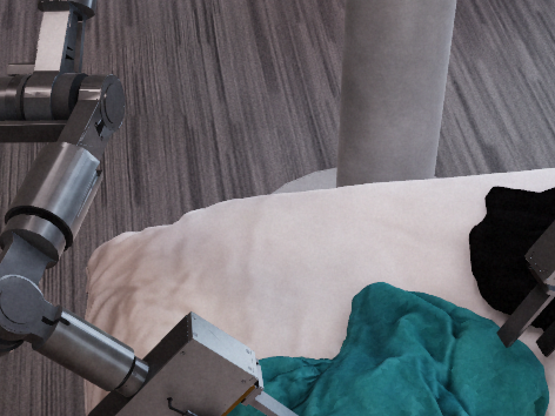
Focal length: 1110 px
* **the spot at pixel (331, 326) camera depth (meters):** 1.38
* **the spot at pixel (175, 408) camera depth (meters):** 1.09
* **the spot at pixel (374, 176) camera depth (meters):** 1.71
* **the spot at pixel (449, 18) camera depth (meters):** 1.55
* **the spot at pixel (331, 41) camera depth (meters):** 2.92
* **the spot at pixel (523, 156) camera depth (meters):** 2.59
